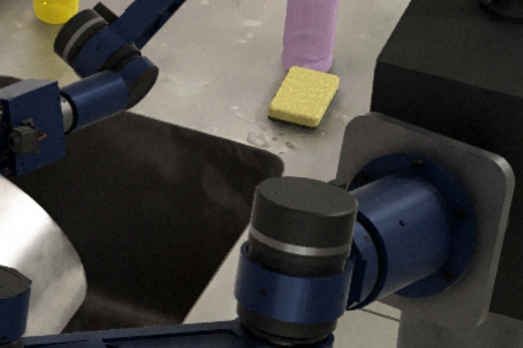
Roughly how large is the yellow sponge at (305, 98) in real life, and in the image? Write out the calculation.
True size ≈ 6.7 cm
Opposite edges: (275, 91), (330, 105)
Size in the image = √((330 - 275)² + (105 - 91)²) = 57 px
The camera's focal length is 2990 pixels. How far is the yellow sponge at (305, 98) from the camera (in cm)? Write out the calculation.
Depth = focal length · true size / size in the image = 2990 · 6.7 / 57 = 351.5 cm
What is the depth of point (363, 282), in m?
2.47
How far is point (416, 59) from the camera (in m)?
2.65
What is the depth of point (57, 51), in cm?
323.6
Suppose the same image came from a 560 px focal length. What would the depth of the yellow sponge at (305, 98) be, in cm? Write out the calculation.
Depth = focal length · true size / size in the image = 560 · 6.7 / 57 = 65.8 cm
